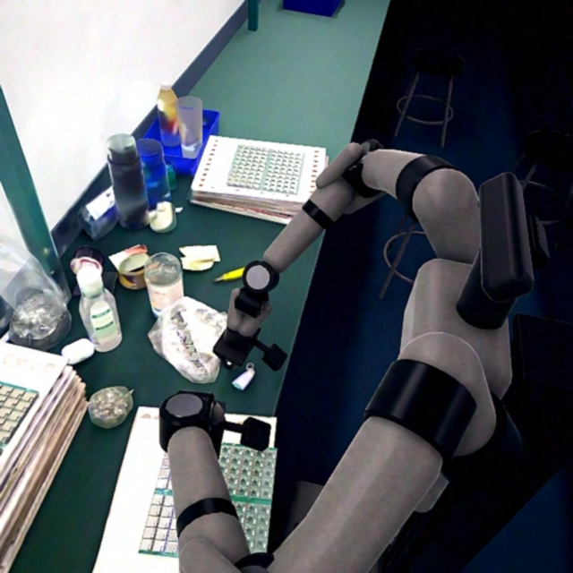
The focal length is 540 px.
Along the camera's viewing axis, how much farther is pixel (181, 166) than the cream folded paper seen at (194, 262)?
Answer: 1 foot
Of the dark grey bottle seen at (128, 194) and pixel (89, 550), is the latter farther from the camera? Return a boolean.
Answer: false
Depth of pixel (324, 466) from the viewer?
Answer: 6 feet
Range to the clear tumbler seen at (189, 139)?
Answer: 6 feet
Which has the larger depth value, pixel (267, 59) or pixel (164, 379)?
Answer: pixel (267, 59)
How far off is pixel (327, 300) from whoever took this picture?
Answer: 8 feet
